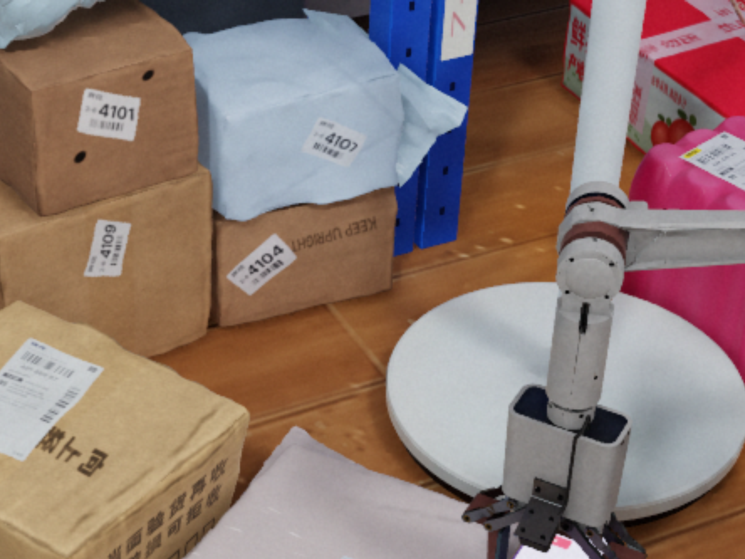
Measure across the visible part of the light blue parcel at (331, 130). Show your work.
Actual size ≈ 19.9 cm
Edge pixels: (307, 10), (346, 199)
Size in the image = √((346 − 307)² + (199 − 10)²) = 193 px
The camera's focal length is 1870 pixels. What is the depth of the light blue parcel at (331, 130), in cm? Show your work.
Depth = focal length × actual size ÷ size in the image = 1870 × 19.9 ÷ 193 = 192.8 cm
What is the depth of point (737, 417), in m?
1.744
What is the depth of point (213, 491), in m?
1.566
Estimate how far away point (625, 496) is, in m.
1.653
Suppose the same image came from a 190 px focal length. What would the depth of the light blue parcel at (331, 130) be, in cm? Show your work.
Depth = focal length × actual size ÷ size in the image = 190 × 19.9 ÷ 193 = 19.6 cm
